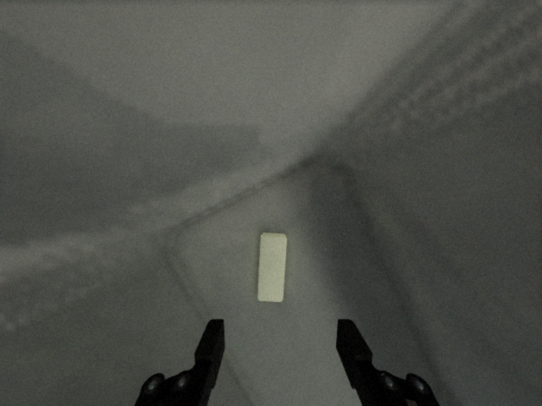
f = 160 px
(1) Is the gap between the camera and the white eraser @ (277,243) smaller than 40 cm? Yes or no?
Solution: Yes.
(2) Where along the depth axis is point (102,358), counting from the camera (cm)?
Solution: 10.8 cm.
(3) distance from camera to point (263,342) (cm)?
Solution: 20.5 cm.
